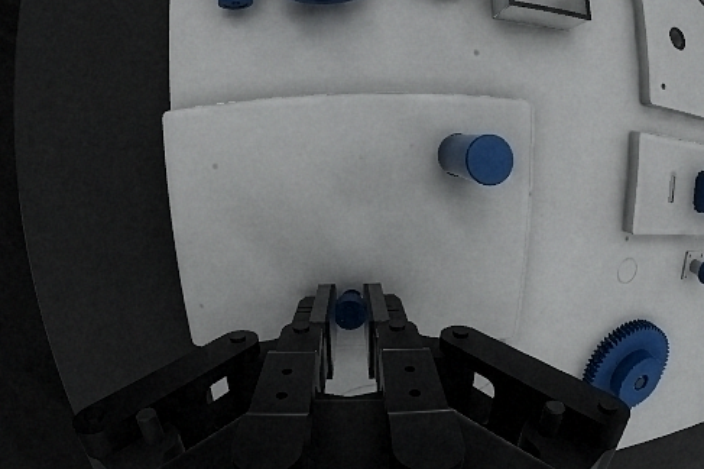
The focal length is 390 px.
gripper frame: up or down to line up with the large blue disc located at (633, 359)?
You'd move down.
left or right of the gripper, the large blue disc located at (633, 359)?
The answer is right.
